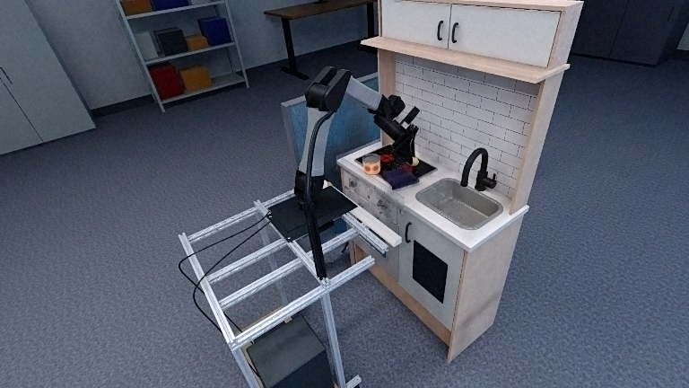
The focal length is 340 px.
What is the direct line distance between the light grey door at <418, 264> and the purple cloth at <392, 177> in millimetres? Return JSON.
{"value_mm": 317}

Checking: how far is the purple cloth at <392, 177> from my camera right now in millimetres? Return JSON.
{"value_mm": 1219}

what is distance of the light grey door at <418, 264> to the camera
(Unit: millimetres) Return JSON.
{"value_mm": 1191}

